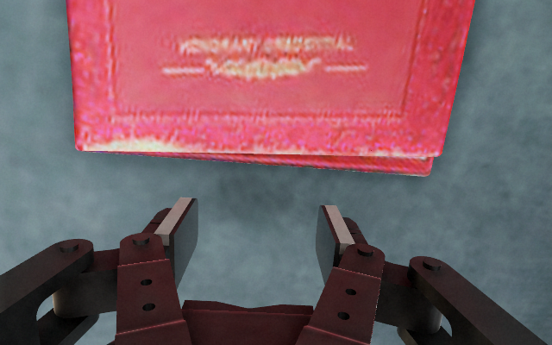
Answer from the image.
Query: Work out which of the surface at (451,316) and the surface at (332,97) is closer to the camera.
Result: the surface at (451,316)
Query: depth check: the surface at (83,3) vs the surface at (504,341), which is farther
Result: the surface at (83,3)
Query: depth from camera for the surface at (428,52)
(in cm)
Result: 14.5 centimeters
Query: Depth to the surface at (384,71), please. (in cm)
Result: 14.6 centimeters
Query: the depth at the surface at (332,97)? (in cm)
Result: 14.9 centimeters
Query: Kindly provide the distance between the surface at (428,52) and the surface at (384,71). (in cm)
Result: 1.9 centimeters
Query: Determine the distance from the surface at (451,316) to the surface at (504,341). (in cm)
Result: 1.3 centimeters
